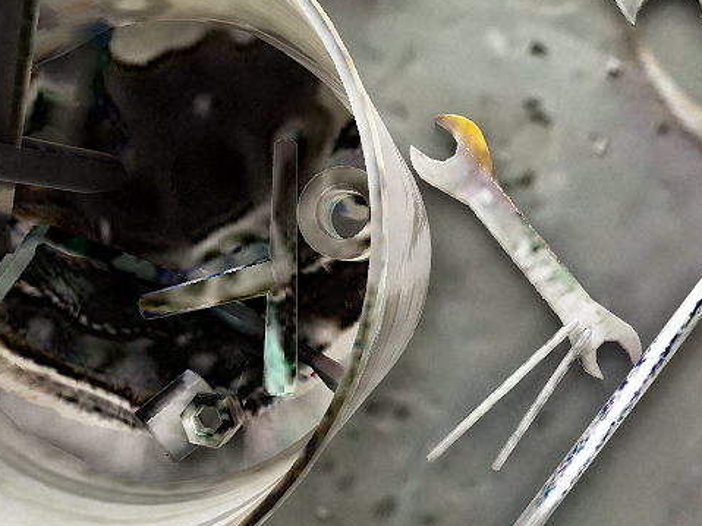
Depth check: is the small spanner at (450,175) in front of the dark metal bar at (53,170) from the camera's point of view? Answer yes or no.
no
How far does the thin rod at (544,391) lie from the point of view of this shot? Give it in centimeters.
27.9cm
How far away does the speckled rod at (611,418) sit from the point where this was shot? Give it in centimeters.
26.9cm
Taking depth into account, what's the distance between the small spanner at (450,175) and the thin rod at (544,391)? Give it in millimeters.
68mm
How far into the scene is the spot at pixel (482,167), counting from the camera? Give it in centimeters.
28.4cm
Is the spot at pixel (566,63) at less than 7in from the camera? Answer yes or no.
no
